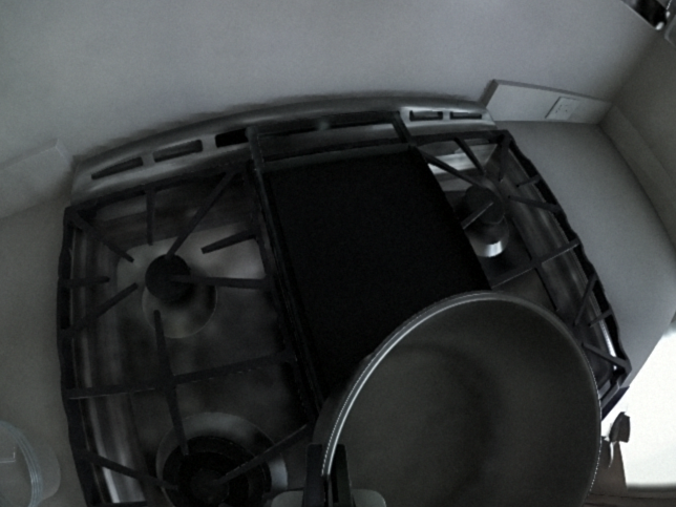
- Please estimate how far the clear plastic container at pixel (35, 450) lies ahead of the gripper tips along its pointing axis. Use cm.
= 6.1
- Tell me how to nudge the arm so it's aiming right at the clear plastic container at pixel (35, 450). Use cm. Positive means right and down.
= [-32.4, +15.3]
